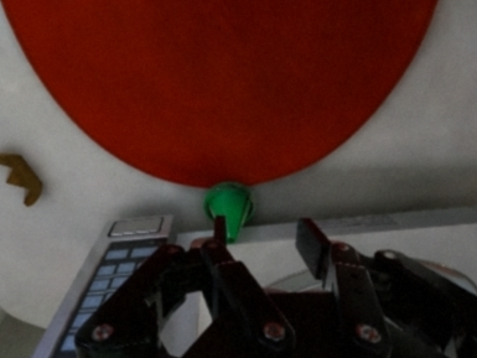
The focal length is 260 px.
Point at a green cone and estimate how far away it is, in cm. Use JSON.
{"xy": [218, 196], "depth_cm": 32.5}
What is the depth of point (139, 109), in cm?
27.4
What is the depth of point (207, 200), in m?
0.33
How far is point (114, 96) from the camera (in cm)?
26.6
